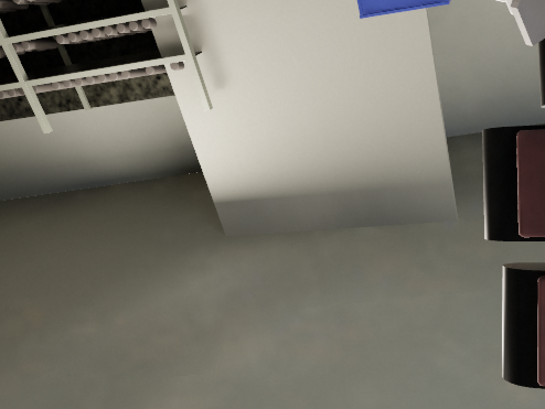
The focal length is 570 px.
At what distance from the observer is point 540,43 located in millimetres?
133

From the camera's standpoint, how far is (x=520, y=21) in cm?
11.3

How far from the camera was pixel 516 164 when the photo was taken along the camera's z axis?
0.118 meters

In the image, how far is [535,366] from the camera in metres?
0.116
